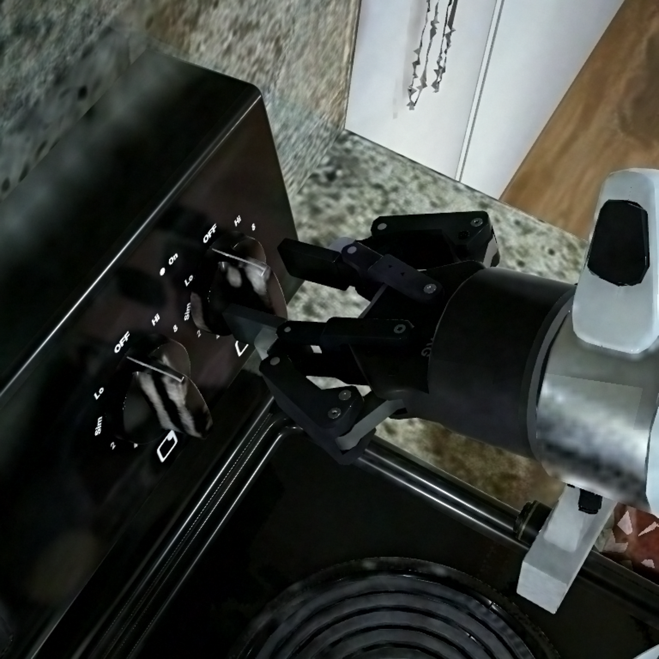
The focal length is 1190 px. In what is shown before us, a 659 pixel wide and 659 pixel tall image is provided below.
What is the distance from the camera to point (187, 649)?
724mm

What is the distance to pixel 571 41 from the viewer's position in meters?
1.98

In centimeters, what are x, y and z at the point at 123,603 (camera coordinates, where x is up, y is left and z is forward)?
(-16.7, 12.5, 72.2)

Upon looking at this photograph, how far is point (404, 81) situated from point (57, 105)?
0.65 metres

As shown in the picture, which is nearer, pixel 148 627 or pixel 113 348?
pixel 113 348

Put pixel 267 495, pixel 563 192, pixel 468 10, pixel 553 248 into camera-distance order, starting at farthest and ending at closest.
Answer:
pixel 563 192 → pixel 468 10 → pixel 553 248 → pixel 267 495

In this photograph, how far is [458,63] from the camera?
1.33 metres

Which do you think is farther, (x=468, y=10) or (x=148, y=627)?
(x=468, y=10)

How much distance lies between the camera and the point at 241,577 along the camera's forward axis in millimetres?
751

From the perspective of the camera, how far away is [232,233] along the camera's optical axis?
0.59 meters

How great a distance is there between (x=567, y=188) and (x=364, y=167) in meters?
1.19

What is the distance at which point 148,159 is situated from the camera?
554 mm

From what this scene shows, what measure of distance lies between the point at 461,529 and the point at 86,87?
379 mm

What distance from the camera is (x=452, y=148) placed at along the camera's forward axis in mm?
1516

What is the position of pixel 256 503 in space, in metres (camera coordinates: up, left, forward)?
(-0.114, 0.048, 0.778)

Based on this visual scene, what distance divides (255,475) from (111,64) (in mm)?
309

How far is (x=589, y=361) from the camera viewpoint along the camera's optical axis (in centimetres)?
44.0
